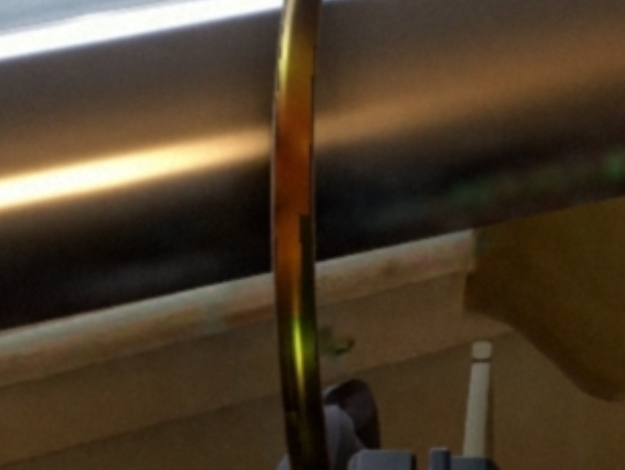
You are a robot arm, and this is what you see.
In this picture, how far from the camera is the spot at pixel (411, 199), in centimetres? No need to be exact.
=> 12
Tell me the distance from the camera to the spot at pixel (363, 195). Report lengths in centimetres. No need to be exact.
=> 12
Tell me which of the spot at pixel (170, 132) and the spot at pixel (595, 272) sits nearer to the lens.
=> spot at pixel (170, 132)
